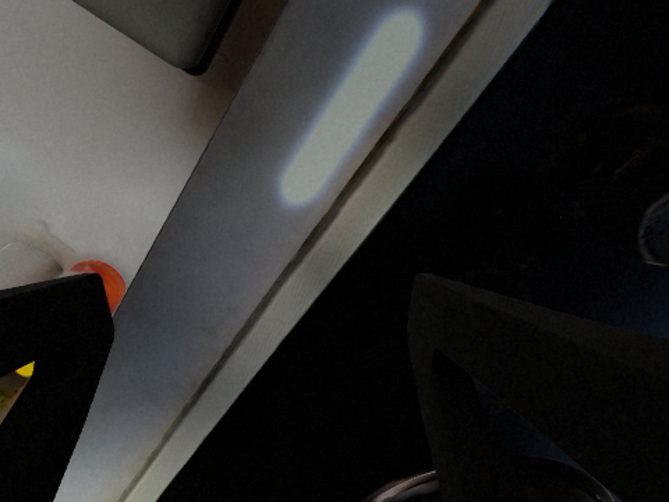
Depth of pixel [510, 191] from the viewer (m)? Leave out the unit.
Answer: 0.191
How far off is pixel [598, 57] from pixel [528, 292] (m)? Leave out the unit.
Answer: 0.108
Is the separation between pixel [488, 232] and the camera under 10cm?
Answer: Nope
